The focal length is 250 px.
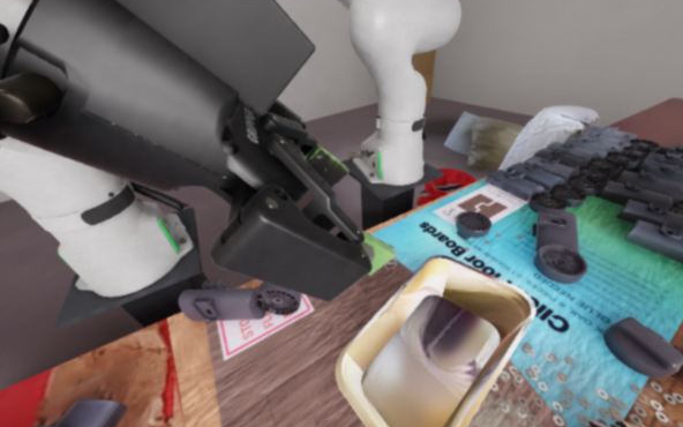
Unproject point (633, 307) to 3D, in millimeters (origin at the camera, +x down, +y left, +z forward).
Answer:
(133, -415, 333)

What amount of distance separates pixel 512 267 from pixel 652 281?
0.641ft

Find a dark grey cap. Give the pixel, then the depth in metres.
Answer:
(482, 226), 0.449 metres

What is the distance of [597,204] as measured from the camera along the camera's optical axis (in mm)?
515

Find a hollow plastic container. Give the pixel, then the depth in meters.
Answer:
(481, 320), 0.337 meters

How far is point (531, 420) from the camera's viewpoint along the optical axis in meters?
0.251

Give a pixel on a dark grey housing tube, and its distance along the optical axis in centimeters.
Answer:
(279, 304), 36.5 centimeters

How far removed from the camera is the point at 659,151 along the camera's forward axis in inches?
24.31

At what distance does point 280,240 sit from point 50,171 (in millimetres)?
428

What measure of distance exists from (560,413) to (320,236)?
35.2 centimetres

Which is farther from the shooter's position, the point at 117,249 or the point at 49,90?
the point at 117,249

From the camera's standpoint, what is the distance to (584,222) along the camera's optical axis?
47.7 centimetres

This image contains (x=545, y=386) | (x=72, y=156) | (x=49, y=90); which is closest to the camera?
(x=49, y=90)

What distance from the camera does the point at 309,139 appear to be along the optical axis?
0.595 ft

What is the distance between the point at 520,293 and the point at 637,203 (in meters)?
0.402

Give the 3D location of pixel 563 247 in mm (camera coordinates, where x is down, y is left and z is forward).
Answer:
(56, -363, 390)

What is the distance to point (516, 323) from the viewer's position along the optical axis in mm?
294

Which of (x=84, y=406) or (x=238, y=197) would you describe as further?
(x=84, y=406)

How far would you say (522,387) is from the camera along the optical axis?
274 millimetres

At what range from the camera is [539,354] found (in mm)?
299
